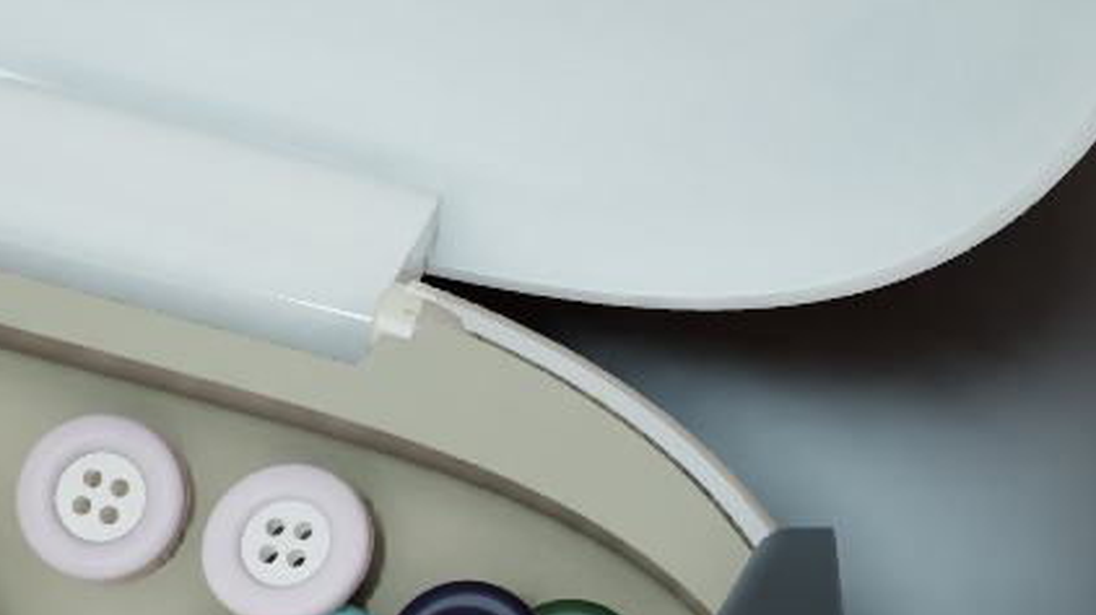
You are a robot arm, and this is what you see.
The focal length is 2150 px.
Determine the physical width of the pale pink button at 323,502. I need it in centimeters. 1
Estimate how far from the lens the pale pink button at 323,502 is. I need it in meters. 0.14
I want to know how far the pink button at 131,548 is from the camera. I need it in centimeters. 14
